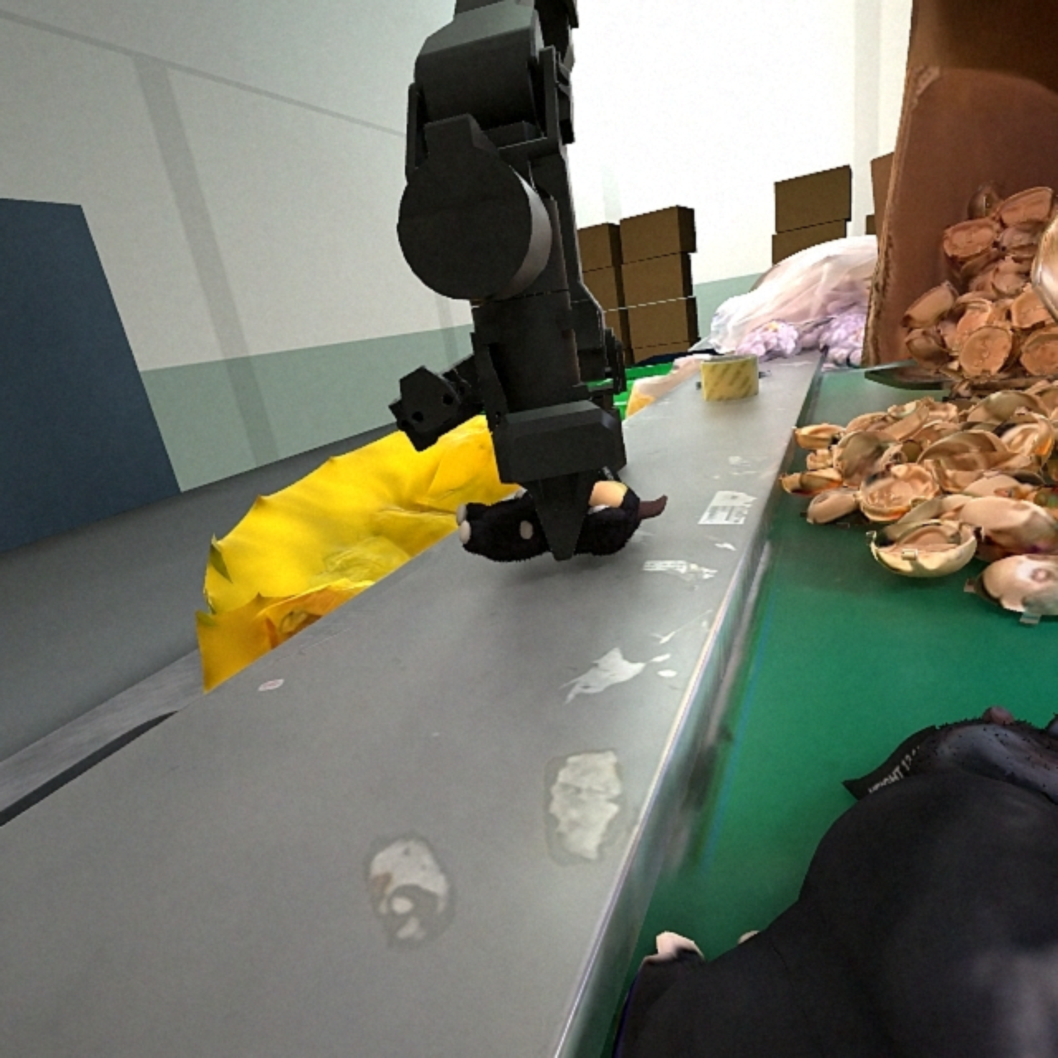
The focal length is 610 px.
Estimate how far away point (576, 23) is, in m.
0.481
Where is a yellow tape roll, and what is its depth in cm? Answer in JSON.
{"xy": [743, 367], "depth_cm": 89.9}
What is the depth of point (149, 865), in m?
0.209
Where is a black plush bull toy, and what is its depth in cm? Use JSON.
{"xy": [516, 541], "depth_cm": 38.0}
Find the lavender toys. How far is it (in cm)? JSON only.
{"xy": [787, 346], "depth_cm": 127.1}
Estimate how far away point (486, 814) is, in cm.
20.7
